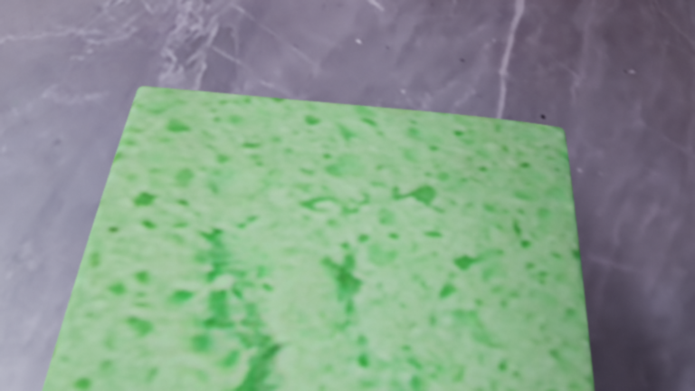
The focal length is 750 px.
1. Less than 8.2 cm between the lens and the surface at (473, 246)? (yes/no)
No
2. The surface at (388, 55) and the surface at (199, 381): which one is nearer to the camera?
Of the surface at (388, 55) and the surface at (199, 381), the shallower in depth is the surface at (199, 381).
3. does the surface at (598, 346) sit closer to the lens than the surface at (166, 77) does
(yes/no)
Yes
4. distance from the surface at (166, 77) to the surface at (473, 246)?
As the crow flies, the surface at (166, 77) to the surface at (473, 246) is 14.2 cm.
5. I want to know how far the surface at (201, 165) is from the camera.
Seen from the camera, the surface at (201, 165) lies at a depth of 11.3 cm.
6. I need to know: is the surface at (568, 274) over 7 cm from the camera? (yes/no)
Yes
